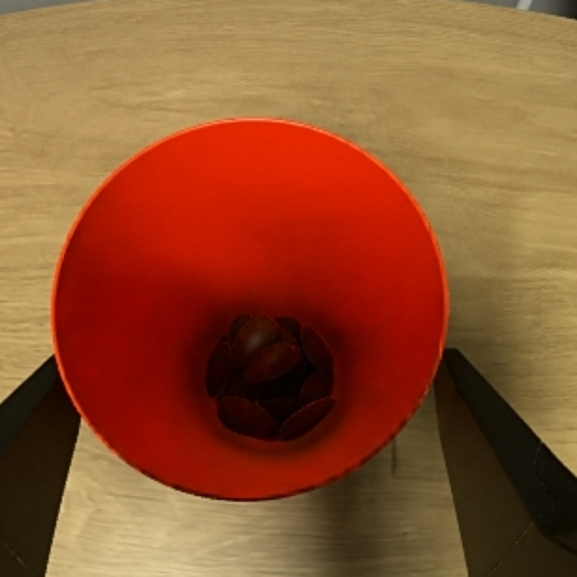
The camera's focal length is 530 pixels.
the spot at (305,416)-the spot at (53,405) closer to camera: the spot at (53,405)
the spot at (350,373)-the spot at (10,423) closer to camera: the spot at (10,423)
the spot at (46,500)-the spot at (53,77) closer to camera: the spot at (46,500)
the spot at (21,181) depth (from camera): 258 millimeters
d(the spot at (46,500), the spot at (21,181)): 211 millimeters
